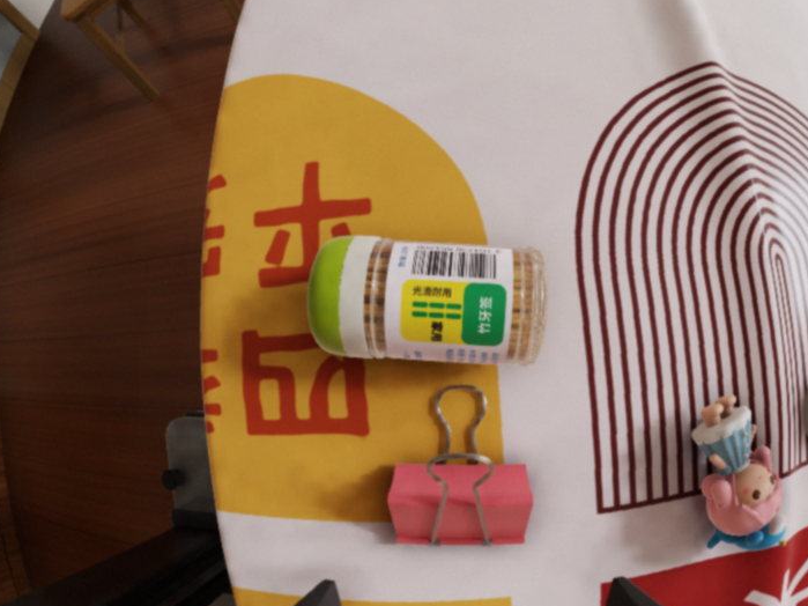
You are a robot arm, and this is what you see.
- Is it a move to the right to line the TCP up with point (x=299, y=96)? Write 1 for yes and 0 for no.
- 0
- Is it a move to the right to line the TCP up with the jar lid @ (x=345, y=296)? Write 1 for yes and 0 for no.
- 0
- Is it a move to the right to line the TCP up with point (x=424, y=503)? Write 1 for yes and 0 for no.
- 0
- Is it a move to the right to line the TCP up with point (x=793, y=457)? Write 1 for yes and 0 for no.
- 1
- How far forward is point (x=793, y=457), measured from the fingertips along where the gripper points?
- Around 5.7 cm forward.
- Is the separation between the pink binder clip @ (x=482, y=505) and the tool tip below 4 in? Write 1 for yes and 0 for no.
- 1
